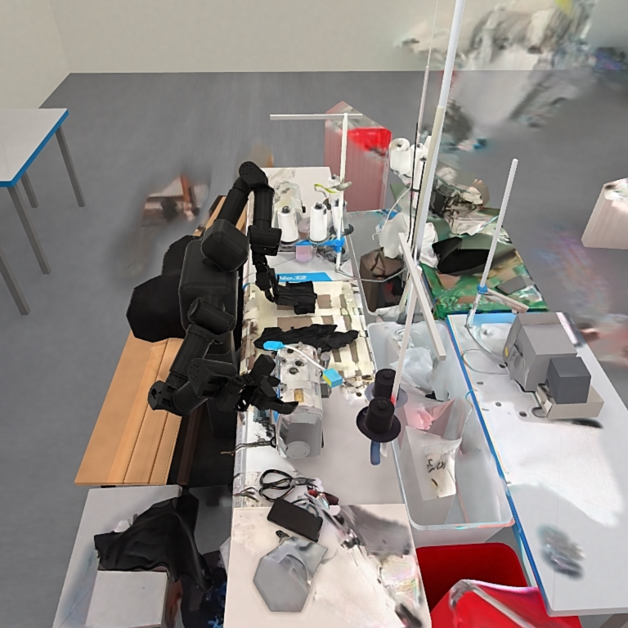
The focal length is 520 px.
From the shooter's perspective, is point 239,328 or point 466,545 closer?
point 466,545

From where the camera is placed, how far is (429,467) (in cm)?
183.0

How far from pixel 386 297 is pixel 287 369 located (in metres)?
1.053

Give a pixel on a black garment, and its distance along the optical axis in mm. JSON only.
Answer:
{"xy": [301, 290], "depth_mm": 2326}

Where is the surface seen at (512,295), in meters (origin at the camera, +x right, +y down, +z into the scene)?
(0.915, -0.085, 2.403)

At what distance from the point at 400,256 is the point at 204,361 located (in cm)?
161.1

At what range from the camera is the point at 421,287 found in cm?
120.5

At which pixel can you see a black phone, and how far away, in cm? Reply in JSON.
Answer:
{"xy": [295, 522], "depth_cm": 155.5}

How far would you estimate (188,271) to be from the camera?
72.21 inches

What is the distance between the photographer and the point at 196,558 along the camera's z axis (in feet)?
6.428

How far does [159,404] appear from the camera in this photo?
1509 mm

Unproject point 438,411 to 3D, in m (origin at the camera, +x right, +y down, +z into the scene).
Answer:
(0.493, 0.386, 2.057)

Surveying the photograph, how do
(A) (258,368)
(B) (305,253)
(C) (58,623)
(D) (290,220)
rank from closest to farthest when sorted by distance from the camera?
1. (A) (258,368)
2. (C) (58,623)
3. (D) (290,220)
4. (B) (305,253)

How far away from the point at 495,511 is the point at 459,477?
29.7cm

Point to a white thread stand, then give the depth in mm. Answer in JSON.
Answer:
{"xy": [338, 242], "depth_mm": 2406}

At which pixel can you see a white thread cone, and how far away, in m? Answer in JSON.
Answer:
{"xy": [284, 212], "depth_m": 2.282}

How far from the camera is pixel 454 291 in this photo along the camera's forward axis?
241.2 centimetres

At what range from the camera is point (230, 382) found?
4.516ft

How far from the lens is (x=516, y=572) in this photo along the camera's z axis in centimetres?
163.4

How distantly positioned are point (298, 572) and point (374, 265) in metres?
1.664

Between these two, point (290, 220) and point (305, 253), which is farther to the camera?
point (305, 253)
